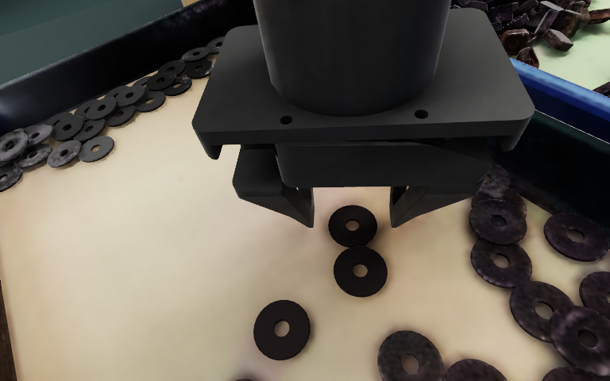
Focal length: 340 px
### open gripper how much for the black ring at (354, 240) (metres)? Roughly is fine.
0.03 m

